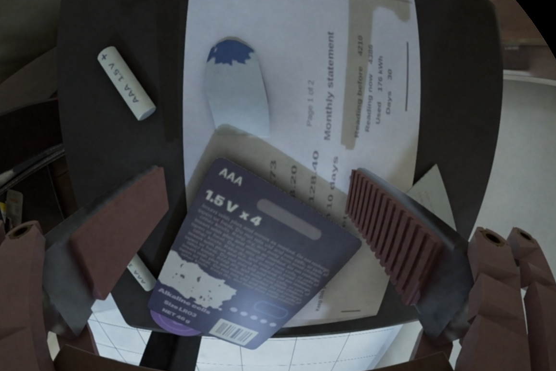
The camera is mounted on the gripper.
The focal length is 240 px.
### Gripper needs to go left or right to reach the white sheet located at (316, 321)? Use a full sentence.
To line up with the white sheet located at (316, 321), the gripper must shift right.

### Gripper needs to go left or right to reach point (362, 66)? Use a full sentence.
To line up with point (362, 66), the gripper must shift right.

### Gripper needs to go left or right to reach point (40, 125)? Use a full sentence.
To line up with point (40, 125), the gripper must shift left.

### How far must the end effector move forward until its tips are level with point (40, 125), in centimetres? A rough figure will do. Use a full sentence.
The forward offset of point (40, 125) from the gripper's fingertips along the approach axis is 5 cm.

### Looking down the gripper's axis, how far ahead of the tips is point (362, 66), in centimetres? A rough figure will do. Use a full sentence.
The gripper's remaining advance to be level with point (362, 66) is 1 cm.

